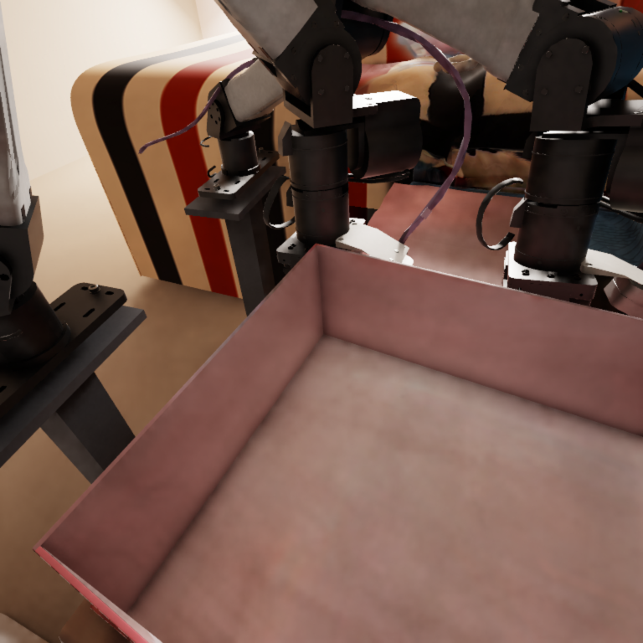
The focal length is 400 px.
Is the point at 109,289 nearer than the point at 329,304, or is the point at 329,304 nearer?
the point at 329,304

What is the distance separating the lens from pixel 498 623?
0.245 meters

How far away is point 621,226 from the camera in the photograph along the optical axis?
1.966 ft

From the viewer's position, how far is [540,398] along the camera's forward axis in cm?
36.0

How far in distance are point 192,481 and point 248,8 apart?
0.331 m

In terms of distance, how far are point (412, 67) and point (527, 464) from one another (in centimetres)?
72.4

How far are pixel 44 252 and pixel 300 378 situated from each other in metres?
1.510

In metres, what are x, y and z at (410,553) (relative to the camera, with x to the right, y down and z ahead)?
(0.062, 0.161, 0.276)

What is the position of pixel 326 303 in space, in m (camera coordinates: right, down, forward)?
(0.005, -0.019, 0.412)

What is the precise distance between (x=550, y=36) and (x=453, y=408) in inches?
11.40

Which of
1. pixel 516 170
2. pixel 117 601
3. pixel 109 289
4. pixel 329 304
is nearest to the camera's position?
pixel 117 601

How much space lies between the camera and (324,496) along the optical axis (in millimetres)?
308

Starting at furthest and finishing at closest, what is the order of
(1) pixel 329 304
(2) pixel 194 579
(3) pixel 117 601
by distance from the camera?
(1) pixel 329 304 > (2) pixel 194 579 > (3) pixel 117 601

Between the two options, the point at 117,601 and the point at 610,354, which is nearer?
the point at 117,601

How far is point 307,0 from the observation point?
0.277 metres

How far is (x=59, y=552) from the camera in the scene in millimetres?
197

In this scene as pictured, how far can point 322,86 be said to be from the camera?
309 mm

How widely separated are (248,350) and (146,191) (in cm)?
91.7

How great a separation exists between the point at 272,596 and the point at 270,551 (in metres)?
0.027

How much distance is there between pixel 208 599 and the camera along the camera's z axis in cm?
26.1

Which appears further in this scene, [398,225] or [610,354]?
[398,225]

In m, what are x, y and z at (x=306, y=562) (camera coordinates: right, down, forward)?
(-0.010, 0.166, 0.275)

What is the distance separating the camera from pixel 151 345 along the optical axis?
107.8 cm
